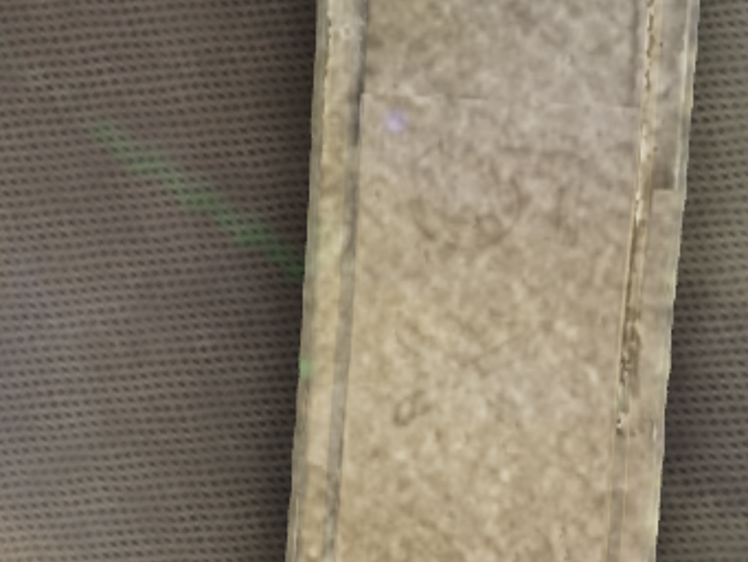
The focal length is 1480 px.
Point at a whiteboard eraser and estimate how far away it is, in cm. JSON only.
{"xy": [442, 205], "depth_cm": 20.2}
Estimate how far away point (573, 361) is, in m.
0.20
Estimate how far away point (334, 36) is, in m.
0.20
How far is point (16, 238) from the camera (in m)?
0.24
